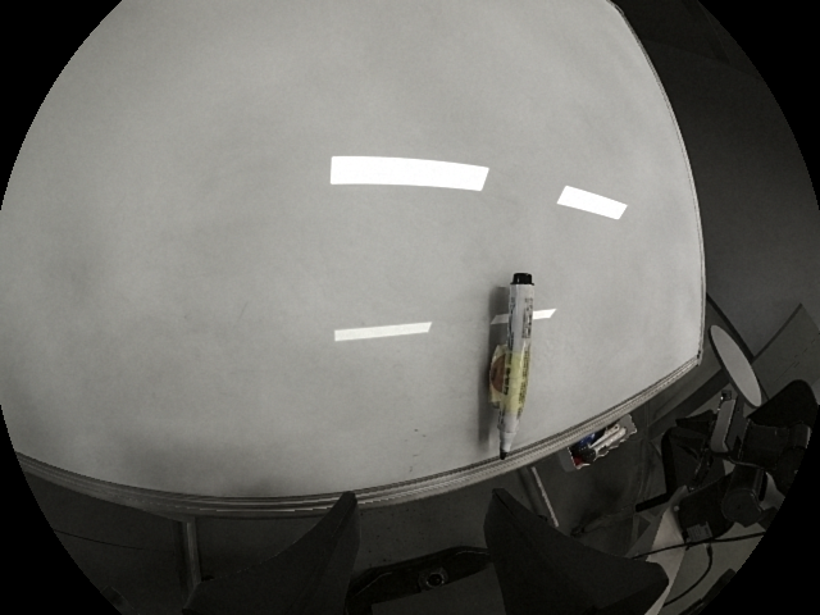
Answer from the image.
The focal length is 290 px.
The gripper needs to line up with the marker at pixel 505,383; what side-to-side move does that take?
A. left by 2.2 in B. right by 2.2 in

B

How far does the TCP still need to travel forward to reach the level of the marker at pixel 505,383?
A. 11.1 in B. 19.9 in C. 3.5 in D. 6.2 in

C

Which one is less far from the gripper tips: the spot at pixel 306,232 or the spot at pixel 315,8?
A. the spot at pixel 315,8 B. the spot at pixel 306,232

B

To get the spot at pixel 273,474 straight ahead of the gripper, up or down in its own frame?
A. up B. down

B

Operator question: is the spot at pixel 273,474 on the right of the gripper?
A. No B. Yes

A

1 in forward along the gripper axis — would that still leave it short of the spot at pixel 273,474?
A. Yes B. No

A

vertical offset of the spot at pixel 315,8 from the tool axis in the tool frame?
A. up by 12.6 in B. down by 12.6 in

A

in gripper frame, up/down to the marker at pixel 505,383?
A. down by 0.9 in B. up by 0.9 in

B

